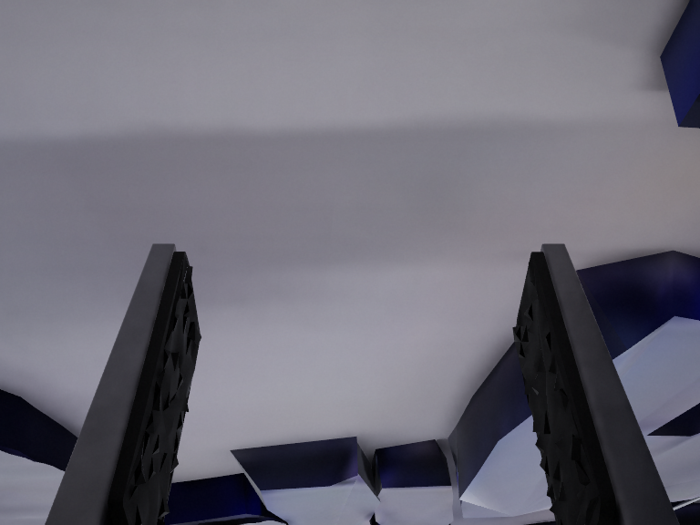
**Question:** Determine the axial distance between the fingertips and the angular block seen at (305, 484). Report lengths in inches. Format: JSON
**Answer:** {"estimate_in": 5.4}

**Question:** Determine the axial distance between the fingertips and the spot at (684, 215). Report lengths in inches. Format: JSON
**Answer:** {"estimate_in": 3.5}

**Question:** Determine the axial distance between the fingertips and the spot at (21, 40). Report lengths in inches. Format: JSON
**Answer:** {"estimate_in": 1.7}

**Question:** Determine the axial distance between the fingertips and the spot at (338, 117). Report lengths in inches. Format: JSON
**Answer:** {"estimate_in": 2.3}

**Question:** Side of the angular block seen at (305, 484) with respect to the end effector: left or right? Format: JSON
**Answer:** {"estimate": "left"}

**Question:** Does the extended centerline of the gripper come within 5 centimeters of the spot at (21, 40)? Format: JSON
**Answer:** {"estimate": false}

